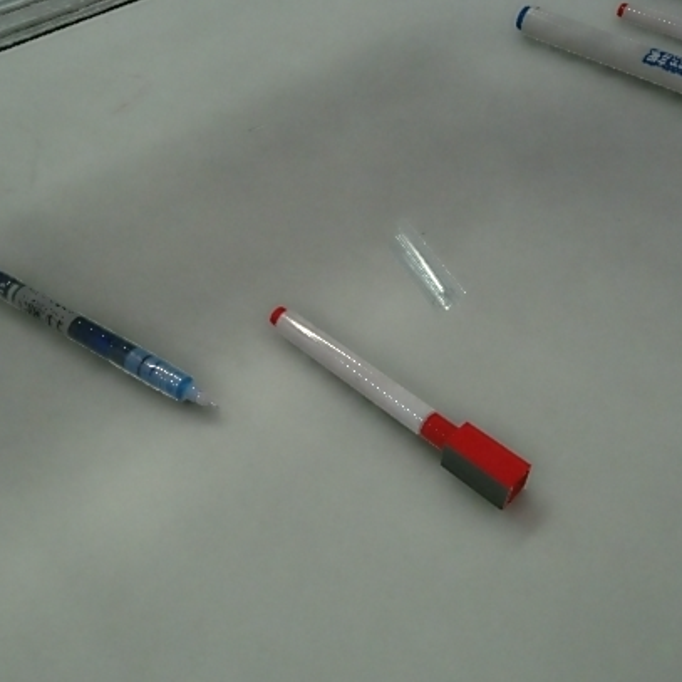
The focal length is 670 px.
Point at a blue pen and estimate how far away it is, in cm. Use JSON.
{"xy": [141, 367], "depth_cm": 22.9}
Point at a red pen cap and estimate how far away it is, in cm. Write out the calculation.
Pixel: (490, 478)
Endpoints: (425, 420), (520, 490)
Apparent span = √((520 − 425)² + (490 − 420)²) = 118 px
Actual span ≈ 3.5 cm
Depth = focal length × actual span / apparent span = 670 × 3.5 / 118 = 19.9 cm
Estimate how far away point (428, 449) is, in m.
0.215
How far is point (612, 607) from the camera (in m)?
0.181
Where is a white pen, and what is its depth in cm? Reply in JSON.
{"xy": [305, 337], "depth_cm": 23.5}
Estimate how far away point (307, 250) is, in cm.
27.9
